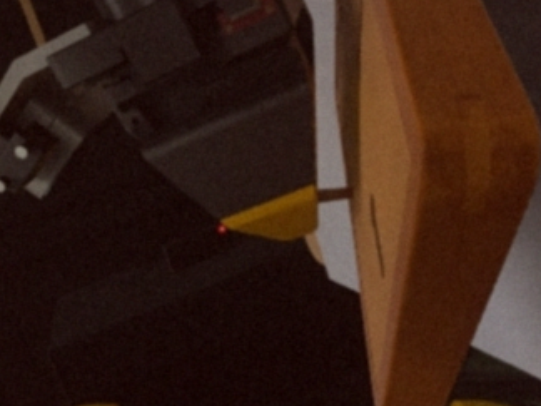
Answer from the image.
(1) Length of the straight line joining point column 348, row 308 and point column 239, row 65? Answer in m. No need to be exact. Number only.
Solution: 1.3
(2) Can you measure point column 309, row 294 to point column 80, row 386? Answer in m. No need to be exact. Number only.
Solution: 0.7
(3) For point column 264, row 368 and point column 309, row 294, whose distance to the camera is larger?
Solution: point column 309, row 294
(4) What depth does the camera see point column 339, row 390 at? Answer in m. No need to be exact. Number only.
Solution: 1.4
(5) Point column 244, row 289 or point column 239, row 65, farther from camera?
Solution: point column 244, row 289
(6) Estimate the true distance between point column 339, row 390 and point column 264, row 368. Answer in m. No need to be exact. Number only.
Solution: 0.2
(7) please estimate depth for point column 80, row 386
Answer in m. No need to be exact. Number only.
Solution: 1.5
